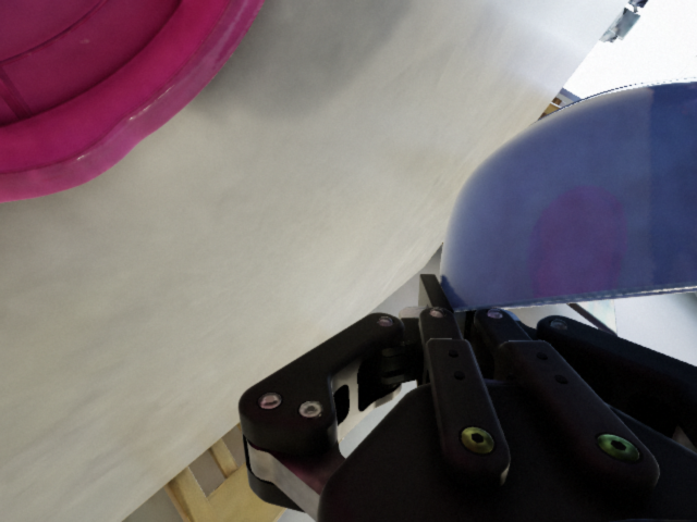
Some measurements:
- 3 in — is the spot at [70, 287] closer than that to the camera? Return JSON.
- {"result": false}
- Compare the depth of the spot at [117, 280] and the spot at [452, 317]; which is closer to the camera? Return JSON.
- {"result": "spot at [452, 317]"}
- Depth estimate for the spot at [22, 331], please. Give it in inches. Return JSON.
- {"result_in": 5.2}
- Tell me how much more distant the spot at [490, 286] is than the spot at [577, 422]. Give it in inches. Return JSON.
- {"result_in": 1.8}
